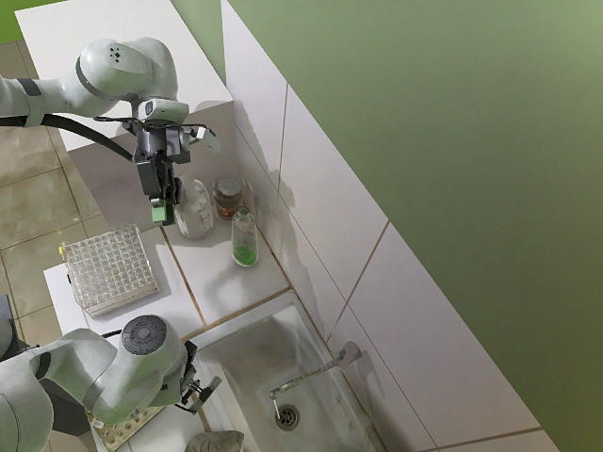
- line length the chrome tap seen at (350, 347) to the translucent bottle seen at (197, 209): 53.9cm
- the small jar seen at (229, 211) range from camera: 123.4cm
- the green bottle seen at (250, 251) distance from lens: 115.3cm
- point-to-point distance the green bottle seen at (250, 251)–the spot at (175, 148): 42.9cm
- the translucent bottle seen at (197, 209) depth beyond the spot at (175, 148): 34.4cm
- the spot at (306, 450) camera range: 122.9cm
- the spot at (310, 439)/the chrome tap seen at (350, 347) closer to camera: The chrome tap seen at (350, 347)
